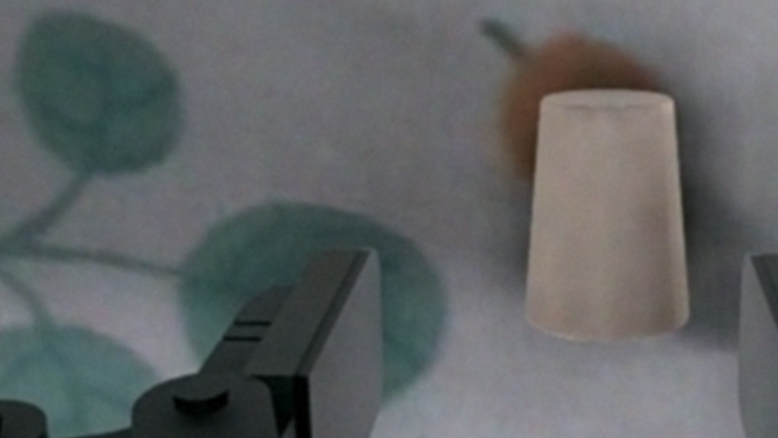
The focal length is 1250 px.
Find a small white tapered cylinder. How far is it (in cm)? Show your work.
Position in the image: (605, 235)
Endpoints: (606, 89), (606, 340)
Apparent size = 340 - 89 = 251 px
True size ~ 3.0 cm
Distance = focal length * true size / apparent size = 1250 * 3.0 / 251 = 14.9 cm
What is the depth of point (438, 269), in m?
0.167
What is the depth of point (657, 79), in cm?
15.9
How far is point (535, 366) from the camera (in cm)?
17.0
